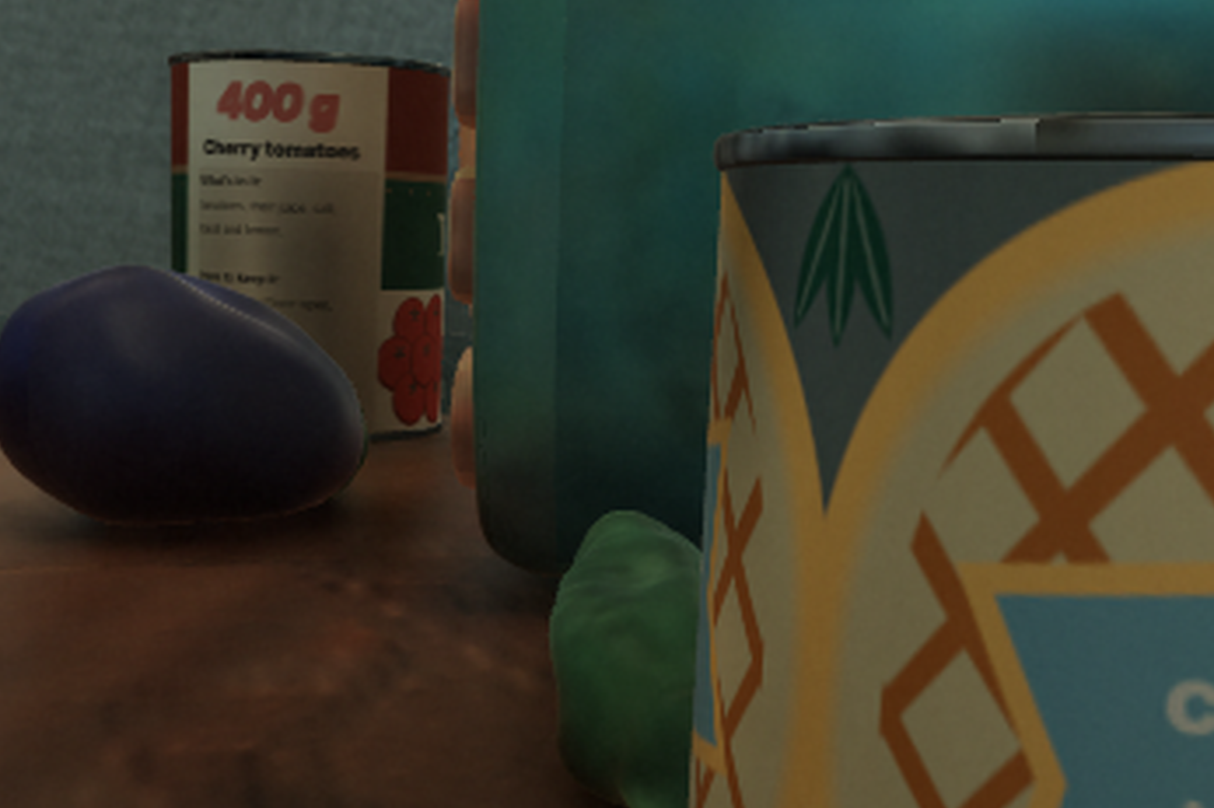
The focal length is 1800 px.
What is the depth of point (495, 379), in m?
0.222
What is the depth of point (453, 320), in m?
0.510
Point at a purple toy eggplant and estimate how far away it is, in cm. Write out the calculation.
Location: (120, 358)
Endpoints: (178, 273), (178, 524)
Size in pixels = 524 - 273 = 251 px
Real size ≈ 3.9 cm
Distance = focal length * real size / size in pixels = 1800 * 3.9 / 251 = 28.0 cm
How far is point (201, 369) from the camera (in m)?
0.267
